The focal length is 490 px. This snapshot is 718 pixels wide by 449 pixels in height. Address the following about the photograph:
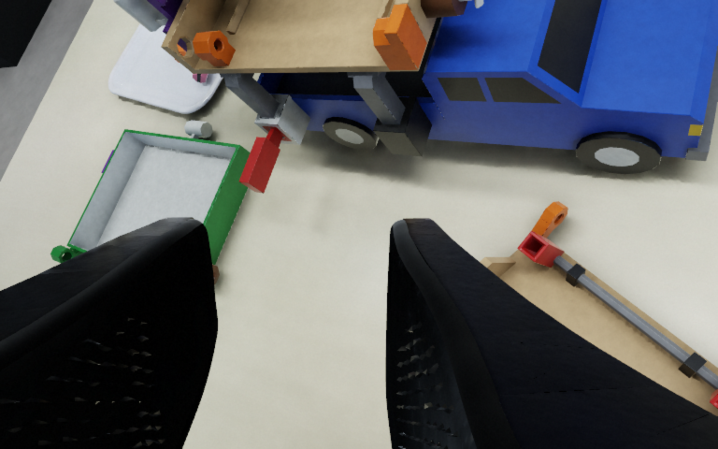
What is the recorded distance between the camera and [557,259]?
27.0cm

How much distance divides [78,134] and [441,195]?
48.6cm

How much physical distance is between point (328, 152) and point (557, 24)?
20.3cm

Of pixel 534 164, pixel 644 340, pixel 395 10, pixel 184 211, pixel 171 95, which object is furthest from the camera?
pixel 171 95

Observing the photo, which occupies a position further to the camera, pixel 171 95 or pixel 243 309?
pixel 171 95

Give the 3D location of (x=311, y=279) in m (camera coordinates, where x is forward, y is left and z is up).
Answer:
(0.361, 0.035, -0.041)

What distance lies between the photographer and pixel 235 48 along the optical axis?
306 mm

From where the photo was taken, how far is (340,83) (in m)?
0.35

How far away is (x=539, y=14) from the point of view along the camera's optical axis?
23.9 cm

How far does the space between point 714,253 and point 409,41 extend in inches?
7.52

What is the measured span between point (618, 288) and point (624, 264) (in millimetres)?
14

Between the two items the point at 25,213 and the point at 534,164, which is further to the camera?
the point at 25,213

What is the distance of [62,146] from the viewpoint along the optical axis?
602 millimetres

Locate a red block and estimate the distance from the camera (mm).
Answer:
(261, 159), 338 mm

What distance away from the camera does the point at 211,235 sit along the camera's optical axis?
0.40 meters

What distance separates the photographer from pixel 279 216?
1.304 ft

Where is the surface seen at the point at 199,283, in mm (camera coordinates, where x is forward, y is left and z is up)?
(67, 22, -8)

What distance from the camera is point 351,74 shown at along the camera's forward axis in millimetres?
261
